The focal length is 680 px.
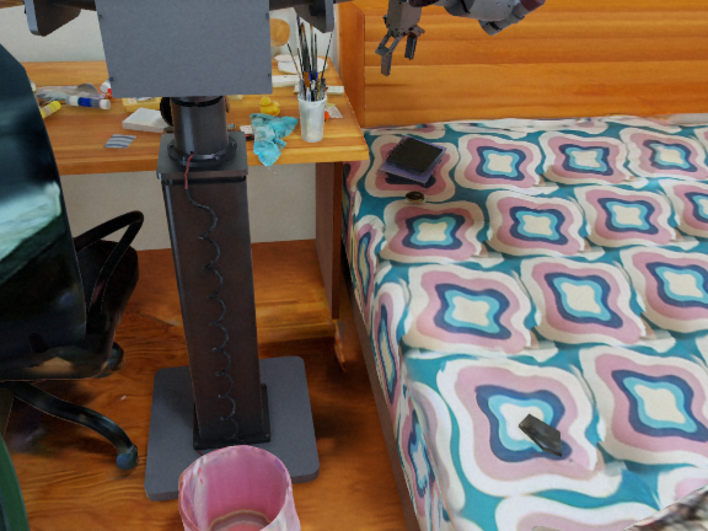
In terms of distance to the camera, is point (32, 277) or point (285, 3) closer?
point (285, 3)

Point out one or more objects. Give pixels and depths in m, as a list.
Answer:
- white cup (311, 129): 1.632 m
- black notebook (416, 159): 2.002 m
- blue cloth (266, 134): 1.620 m

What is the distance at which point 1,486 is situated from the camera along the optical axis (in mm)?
931

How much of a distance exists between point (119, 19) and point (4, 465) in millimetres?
695

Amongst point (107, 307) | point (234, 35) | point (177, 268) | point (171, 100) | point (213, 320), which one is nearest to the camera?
point (234, 35)

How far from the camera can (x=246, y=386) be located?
1648 millimetres

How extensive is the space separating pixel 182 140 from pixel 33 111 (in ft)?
0.868

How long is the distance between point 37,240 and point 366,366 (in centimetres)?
103.2

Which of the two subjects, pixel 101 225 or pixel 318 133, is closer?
pixel 101 225

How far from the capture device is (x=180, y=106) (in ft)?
4.109

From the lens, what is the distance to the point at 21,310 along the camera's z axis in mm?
1319

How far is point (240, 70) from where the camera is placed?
118.9 cm

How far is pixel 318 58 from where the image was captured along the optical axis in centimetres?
208.5

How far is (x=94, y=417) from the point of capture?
167.3cm

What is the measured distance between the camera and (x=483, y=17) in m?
1.393

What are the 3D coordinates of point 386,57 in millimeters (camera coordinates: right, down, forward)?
(77, -489, 1599)

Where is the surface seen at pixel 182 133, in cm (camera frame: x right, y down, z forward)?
(-32.0, -24.7, 128.5)

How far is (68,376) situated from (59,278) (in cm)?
25.2
